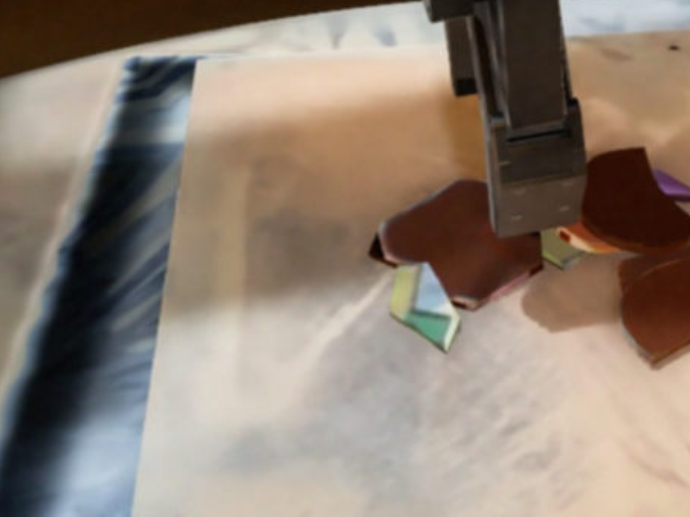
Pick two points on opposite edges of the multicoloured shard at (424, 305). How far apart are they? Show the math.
Physical size ≈ 1.9 cm
Endpoints: (409, 329), (439, 283)
Size in pixels = √((439 − 409)² + (329 − 283)²) = 55 px
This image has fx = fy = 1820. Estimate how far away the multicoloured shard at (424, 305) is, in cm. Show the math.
Distance = focal length × physical size ÷ size in pixels = 1820 × 1.9 ÷ 55 = 62.9 cm
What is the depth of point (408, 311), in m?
0.60
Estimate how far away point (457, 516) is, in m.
0.54
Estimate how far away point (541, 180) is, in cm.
53.3
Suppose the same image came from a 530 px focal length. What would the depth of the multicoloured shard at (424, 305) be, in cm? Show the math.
Distance = focal length × physical size ÷ size in pixels = 530 × 1.9 ÷ 55 = 18.3 cm
